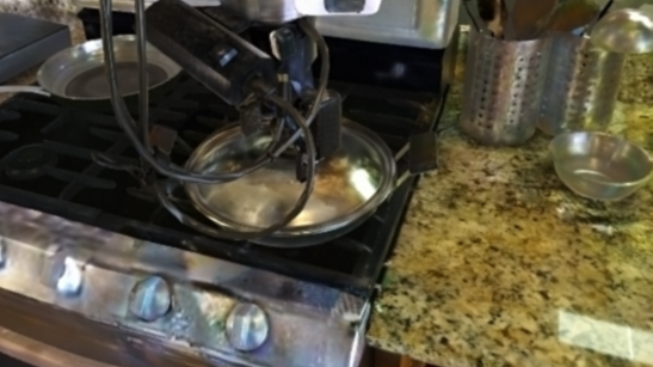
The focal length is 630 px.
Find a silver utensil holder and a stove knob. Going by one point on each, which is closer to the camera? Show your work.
Silver utensil holder: at (511, 83), depth ≈ 94.9 cm
Stove knob: at (250, 324), depth ≈ 70.4 cm
Compare the depths: 70.4 < 94.9
Closer to the camera: stove knob
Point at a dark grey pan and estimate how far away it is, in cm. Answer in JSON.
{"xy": [420, 144], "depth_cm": 77.5}
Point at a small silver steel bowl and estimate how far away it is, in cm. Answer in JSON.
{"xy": [587, 166], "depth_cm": 93.5}
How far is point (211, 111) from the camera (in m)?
1.127
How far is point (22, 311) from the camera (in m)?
0.854
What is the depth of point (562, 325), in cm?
69.3
